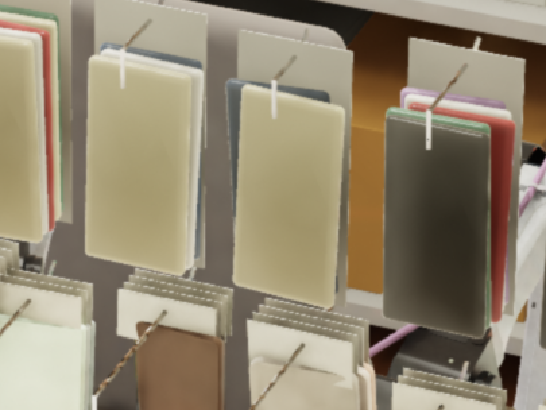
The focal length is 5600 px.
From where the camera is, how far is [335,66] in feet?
12.870

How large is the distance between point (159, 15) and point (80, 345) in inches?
14.11

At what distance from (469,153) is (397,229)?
9.0 centimetres

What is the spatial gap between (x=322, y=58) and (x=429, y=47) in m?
0.075

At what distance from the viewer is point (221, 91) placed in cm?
554.9

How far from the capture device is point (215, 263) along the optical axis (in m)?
5.606

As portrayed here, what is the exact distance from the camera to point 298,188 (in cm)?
395.9

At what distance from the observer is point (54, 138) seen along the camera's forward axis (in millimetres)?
4067

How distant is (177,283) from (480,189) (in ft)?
1.278

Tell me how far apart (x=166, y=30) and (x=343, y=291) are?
227 mm

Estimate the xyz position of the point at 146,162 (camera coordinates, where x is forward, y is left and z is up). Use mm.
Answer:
(3999, 91, 30)

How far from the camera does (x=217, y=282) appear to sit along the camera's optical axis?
561.1 centimetres

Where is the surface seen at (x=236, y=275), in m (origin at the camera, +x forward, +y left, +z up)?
(4.015, 0.026, -0.051)

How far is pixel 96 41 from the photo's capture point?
4003 mm

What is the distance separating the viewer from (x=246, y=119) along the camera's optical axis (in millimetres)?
3951

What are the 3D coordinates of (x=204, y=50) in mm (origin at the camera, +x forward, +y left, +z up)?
(3972, 49, 109)

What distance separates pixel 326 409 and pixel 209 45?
139.4cm

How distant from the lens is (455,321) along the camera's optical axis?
3.960 meters
